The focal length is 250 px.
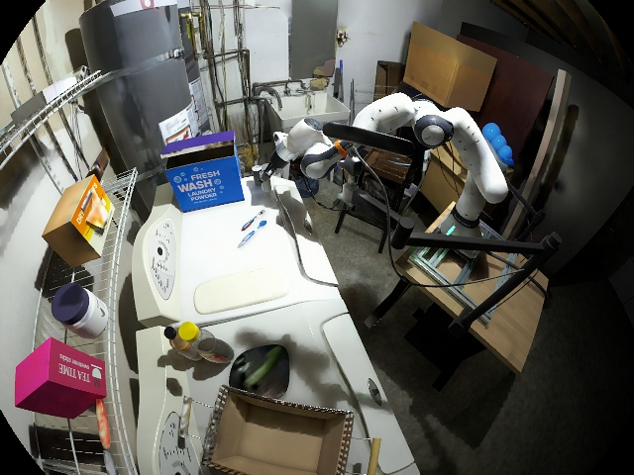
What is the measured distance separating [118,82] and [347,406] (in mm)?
1422

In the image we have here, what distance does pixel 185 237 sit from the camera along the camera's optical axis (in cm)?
89.1

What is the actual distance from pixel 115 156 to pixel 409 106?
1.487m

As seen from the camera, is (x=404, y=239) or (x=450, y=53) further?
(x=450, y=53)

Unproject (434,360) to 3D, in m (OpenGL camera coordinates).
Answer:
(0.704, -0.739, -1.249)

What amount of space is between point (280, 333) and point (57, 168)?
1011mm

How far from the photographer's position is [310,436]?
0.500 m

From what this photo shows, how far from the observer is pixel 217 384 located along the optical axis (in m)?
0.576

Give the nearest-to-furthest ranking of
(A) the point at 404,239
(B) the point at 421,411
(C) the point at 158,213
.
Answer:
(A) the point at 404,239 < (C) the point at 158,213 < (B) the point at 421,411

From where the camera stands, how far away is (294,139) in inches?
31.07

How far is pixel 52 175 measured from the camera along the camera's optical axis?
48.1 centimetres

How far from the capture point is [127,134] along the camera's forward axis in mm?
837

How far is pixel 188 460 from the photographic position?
381 mm

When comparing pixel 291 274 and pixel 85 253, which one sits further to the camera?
pixel 291 274

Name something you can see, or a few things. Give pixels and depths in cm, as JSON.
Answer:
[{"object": "pink box", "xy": [85, 381], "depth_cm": 23.3}, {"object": "cream rounded slab", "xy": [234, 285], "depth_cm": 77.0}, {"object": "brown basket", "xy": [253, 435], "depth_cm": 49.1}, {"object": "food box", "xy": [78, 203], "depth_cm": 38.4}, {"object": "large white appliance", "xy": [298, 215], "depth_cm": 105.4}, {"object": "blue laundry powder box", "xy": [218, 174], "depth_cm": 88.5}]

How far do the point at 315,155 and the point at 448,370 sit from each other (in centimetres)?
137.4

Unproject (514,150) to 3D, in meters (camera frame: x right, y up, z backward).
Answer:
(1.465, 0.642, -1.353)

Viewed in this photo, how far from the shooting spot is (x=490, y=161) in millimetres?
663
